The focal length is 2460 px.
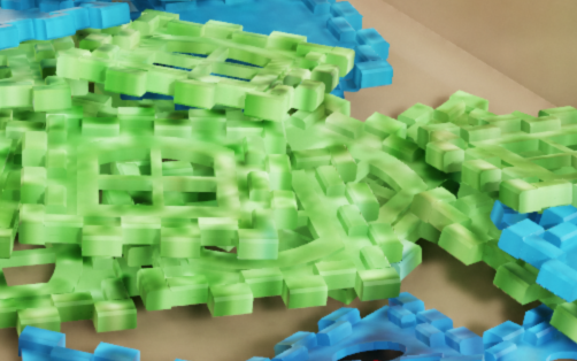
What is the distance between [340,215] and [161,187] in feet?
0.117

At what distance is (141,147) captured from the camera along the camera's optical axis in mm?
490

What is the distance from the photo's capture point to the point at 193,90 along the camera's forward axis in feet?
1.607

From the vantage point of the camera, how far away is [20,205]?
474mm

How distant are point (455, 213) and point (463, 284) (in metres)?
0.017

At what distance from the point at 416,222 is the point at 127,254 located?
0.061 metres

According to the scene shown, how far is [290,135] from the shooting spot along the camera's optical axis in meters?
0.519

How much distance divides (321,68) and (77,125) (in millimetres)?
53

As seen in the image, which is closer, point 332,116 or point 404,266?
point 404,266

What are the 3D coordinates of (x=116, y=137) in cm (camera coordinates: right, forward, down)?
(-3.5, 49.5, -0.9)

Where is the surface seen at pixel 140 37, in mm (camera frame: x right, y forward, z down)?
(-32, 529, -31)

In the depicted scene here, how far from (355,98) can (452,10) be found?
1.60 inches

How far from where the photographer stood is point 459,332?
1.440 ft

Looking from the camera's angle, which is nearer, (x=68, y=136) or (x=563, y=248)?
(x=563, y=248)

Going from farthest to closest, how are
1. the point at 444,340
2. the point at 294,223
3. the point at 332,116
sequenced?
1. the point at 332,116
2. the point at 294,223
3. the point at 444,340

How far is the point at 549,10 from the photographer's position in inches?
21.64

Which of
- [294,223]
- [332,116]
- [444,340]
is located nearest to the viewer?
[444,340]

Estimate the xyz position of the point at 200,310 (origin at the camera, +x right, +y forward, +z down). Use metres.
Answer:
(-0.017, 0.472, 0.025)

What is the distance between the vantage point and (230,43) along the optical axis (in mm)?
529

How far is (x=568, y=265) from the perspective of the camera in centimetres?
45.6

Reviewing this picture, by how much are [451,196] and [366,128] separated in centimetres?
4.1

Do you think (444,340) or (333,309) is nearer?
(444,340)

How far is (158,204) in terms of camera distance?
0.471 metres
